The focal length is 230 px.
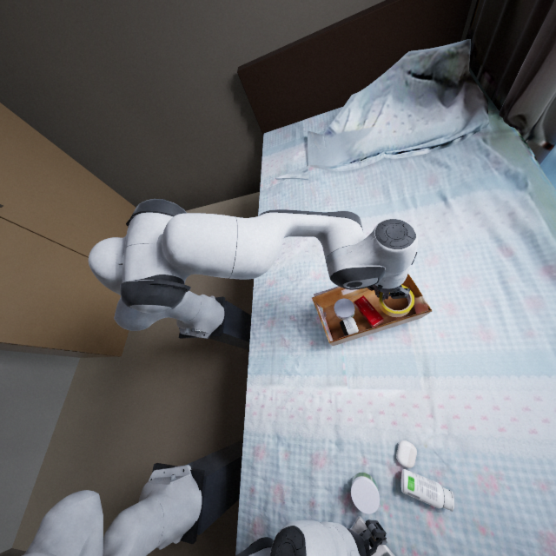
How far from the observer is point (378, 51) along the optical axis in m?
1.06

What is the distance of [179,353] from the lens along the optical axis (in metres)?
1.59

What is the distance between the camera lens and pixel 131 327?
64.1 centimetres

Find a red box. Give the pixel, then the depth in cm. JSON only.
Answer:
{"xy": [372, 321], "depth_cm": 73.3}

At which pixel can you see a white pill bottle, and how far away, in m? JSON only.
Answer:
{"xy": [434, 494], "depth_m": 0.533}

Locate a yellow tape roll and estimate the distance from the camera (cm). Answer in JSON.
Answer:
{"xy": [389, 313], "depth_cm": 68.0}

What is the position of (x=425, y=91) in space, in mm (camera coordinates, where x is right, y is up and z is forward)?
(630, 797, 978)

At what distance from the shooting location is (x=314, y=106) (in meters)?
1.28

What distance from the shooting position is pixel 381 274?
0.46m

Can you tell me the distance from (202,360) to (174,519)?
0.91 meters

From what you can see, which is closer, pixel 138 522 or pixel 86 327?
pixel 138 522

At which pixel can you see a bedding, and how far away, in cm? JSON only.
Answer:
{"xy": [441, 110], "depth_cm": 93.4}

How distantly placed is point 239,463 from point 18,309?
1.38 meters

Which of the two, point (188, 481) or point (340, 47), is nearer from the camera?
point (188, 481)

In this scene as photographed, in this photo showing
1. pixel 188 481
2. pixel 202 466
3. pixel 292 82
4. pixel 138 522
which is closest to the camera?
pixel 138 522

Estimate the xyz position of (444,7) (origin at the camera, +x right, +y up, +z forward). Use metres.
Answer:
(0.681, 1.107, 0.935)

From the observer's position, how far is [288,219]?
452 mm

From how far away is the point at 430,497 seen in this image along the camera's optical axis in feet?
1.75

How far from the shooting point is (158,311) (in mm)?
408

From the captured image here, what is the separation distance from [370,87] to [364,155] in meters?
0.34

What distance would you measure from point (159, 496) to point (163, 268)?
70.8 centimetres
